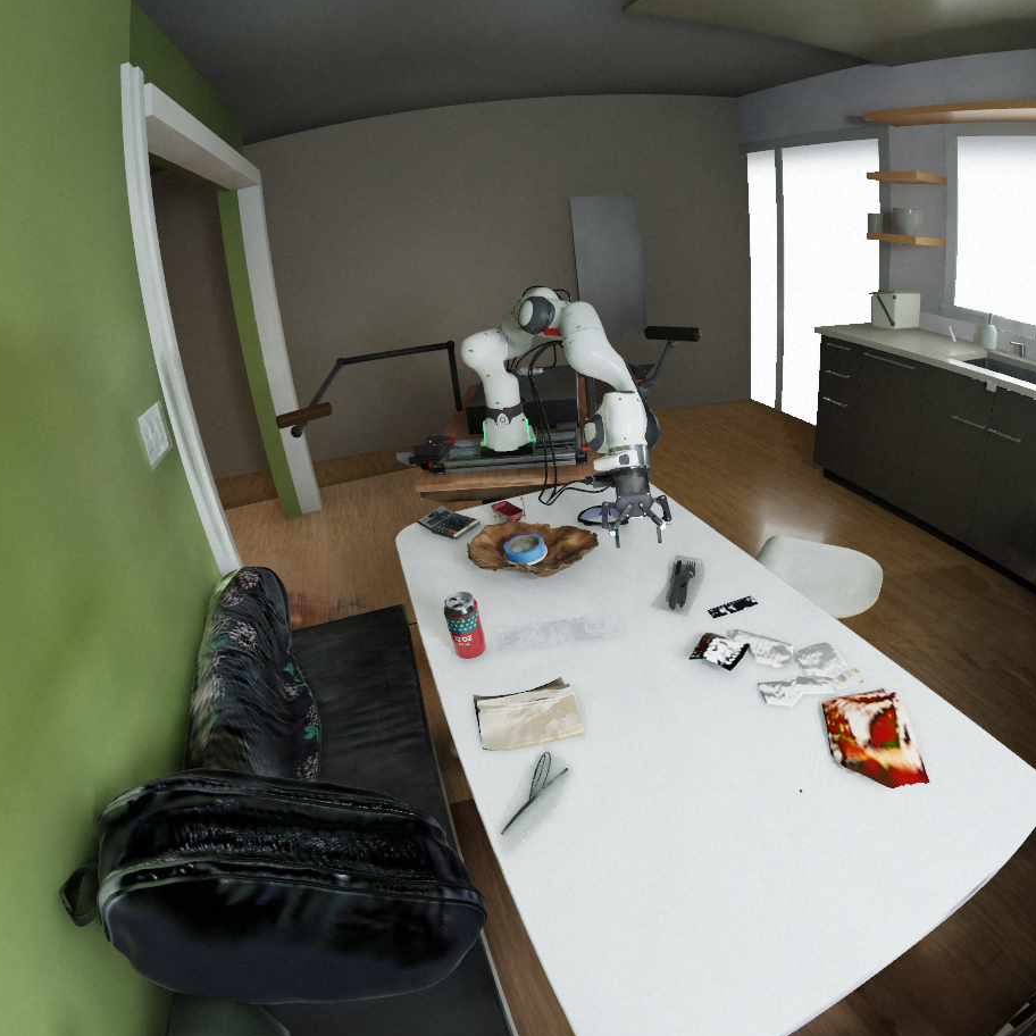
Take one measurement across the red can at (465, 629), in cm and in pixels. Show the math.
True size ≈ 13.2 cm
Opposite edges: (456, 591), (473, 658)
Size in pixels = √((473 − 456)² + (658 − 591)²) = 69 px
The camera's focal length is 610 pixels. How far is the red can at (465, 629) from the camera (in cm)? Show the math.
Depth = focal length × true size / size in pixels = 610 × 13.2 / 69 = 116.7 cm
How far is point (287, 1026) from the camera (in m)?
0.58
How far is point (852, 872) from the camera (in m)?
0.64
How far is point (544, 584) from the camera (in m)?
1.35
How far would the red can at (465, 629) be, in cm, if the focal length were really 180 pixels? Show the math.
Depth = focal length × true size / size in pixels = 180 × 13.2 / 69 = 34.4 cm
